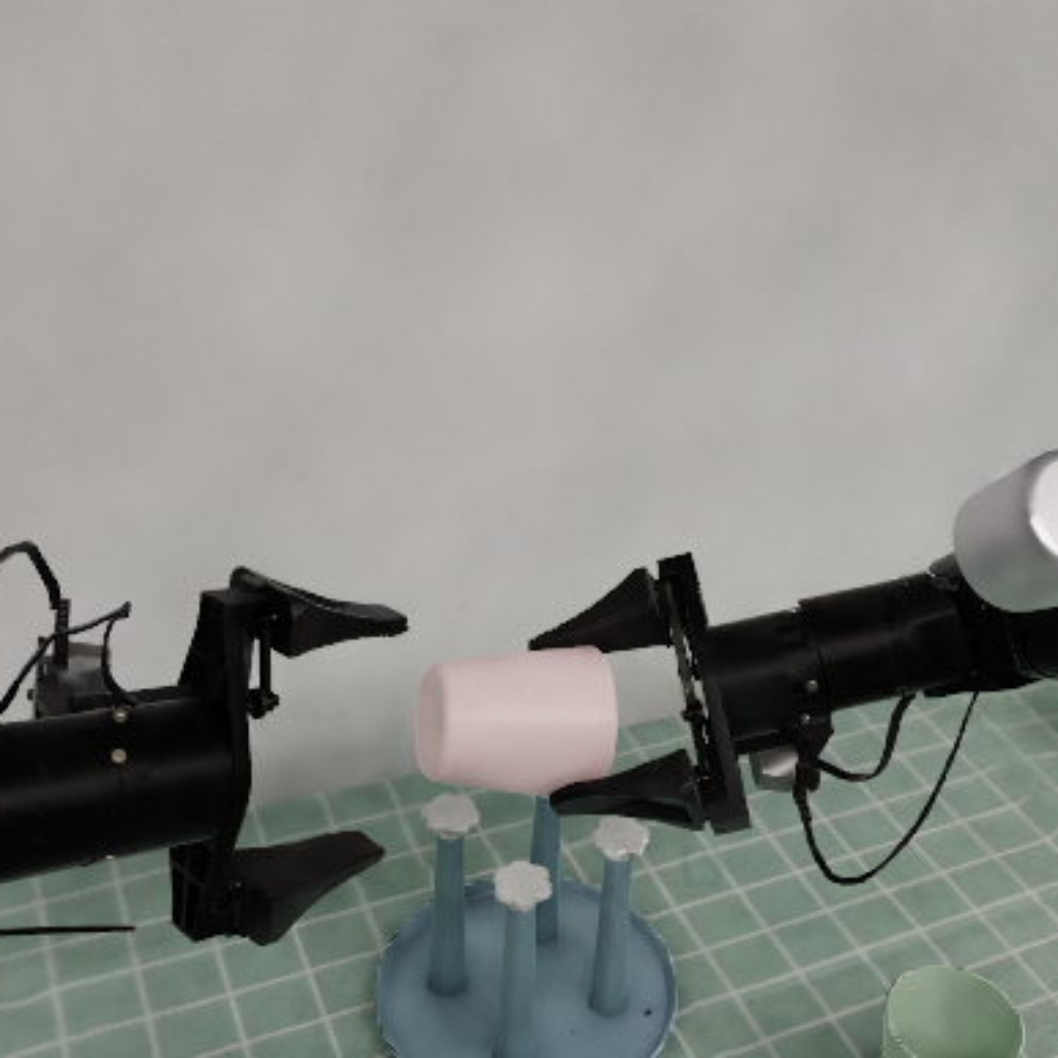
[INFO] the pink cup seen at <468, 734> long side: 9.9 centimeters
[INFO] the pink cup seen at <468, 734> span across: 6.6 centimeters
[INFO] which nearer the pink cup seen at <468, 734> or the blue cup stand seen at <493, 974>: the pink cup
